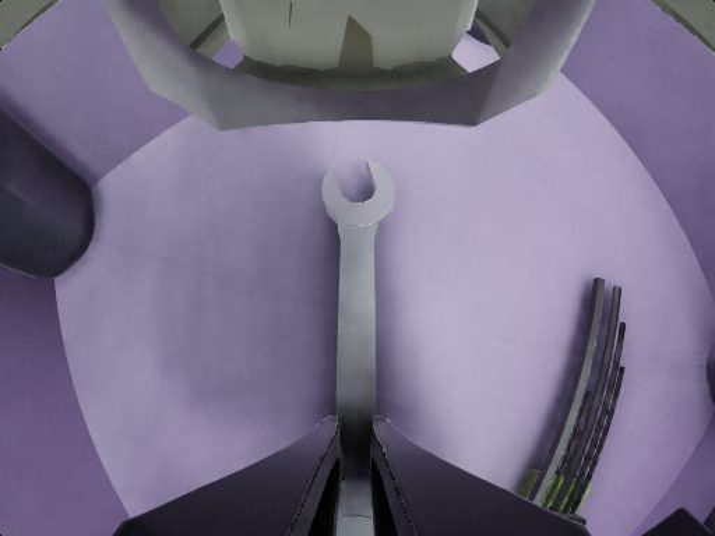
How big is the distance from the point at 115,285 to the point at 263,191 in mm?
92

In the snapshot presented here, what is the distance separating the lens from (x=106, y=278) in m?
0.124

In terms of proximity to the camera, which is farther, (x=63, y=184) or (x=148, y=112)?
(x=148, y=112)

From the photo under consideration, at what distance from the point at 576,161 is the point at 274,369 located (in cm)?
18.8

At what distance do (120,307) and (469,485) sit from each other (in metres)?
0.158

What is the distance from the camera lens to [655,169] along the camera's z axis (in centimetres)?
12.9

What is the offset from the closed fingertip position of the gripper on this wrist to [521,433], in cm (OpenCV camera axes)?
(6.8, 1.5, 1.3)

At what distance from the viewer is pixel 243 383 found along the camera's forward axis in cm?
11.0

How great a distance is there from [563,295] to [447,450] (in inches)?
3.29

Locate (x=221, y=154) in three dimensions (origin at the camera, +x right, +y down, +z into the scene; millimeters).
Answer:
(-71, -59, 141)

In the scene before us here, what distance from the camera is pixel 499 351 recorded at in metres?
0.111

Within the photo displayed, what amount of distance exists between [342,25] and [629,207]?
19.9cm

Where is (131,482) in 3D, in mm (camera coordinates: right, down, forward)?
(-110, 105, 95)

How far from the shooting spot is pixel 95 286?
123mm

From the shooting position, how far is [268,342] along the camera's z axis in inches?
4.51

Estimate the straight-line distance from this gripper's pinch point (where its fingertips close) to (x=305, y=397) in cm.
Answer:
2.8

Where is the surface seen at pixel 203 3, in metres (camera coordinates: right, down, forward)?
(-0.017, -0.028, 0.021)

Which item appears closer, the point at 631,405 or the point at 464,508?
the point at 464,508

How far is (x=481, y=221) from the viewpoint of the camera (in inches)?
4.99

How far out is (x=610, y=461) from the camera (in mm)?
92

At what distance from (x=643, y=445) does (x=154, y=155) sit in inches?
12.53

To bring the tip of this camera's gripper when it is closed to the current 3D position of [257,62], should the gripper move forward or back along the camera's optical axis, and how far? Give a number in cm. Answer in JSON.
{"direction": "back", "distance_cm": 7.0}

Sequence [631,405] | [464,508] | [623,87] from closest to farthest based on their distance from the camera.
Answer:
[464,508], [631,405], [623,87]

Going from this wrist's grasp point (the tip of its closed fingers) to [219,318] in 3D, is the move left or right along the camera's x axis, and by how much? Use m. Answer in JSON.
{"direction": "left", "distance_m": 0.056}

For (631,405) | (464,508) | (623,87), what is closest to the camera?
(464,508)

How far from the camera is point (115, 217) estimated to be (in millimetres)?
134

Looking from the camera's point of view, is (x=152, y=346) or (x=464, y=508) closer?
(x=464, y=508)
